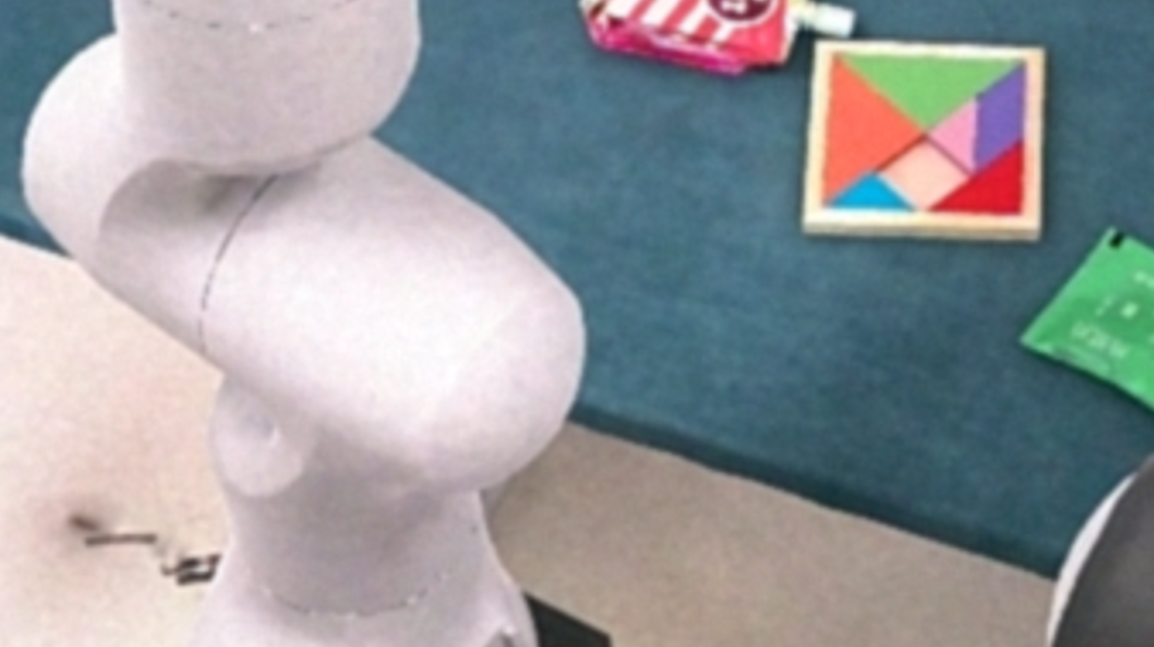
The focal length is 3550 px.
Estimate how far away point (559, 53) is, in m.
1.906
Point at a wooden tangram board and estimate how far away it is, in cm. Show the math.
Location: (929, 169)
Edges: (808, 136), (1040, 143)
Size in the image = √((1040 − 808)² + (143 − 136)²) = 232 px
Actual size ≈ 11.8 cm
Distance = focal length × actual size ÷ size in the image = 3550 × 11.8 ÷ 232 = 180.6 cm
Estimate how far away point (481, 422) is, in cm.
132.5
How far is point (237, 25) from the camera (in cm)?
122.6
